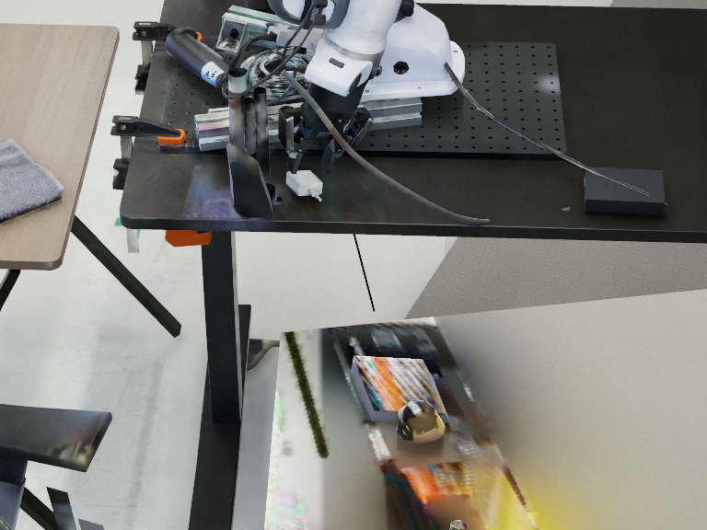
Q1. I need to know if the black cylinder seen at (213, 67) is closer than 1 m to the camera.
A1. nope

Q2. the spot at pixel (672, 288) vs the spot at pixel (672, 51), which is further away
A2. spot at pixel (672, 288)

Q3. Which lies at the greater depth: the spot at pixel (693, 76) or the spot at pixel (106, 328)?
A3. spot at pixel (106, 328)

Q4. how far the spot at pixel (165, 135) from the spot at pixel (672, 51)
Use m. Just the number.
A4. 0.83

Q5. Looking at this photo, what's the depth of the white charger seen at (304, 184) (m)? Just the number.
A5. 2.69

